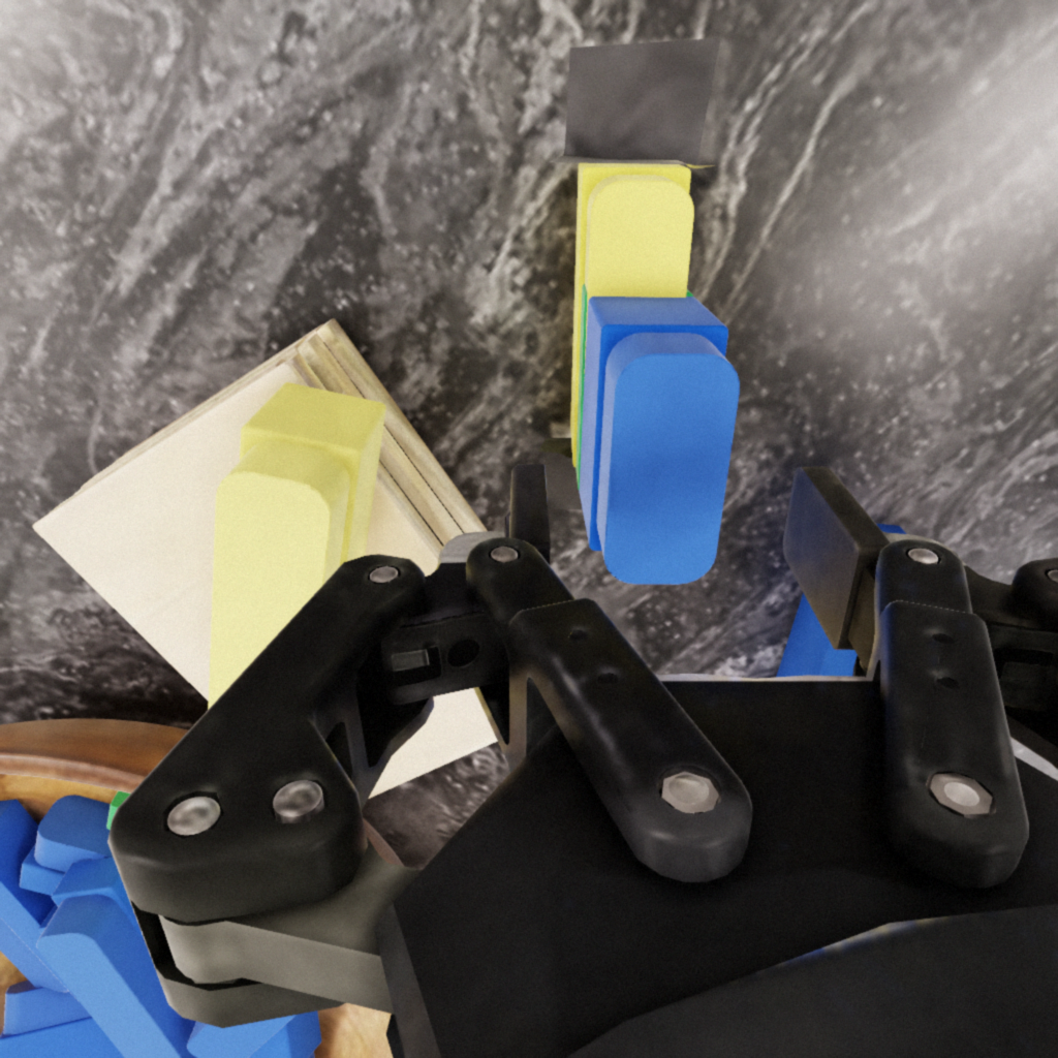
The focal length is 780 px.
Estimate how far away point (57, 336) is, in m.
0.291
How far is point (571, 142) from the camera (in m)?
0.256
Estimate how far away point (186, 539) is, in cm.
26.2
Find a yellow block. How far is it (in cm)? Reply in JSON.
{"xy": [635, 214], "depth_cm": 21.1}
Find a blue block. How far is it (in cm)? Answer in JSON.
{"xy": [690, 385], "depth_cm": 17.6}
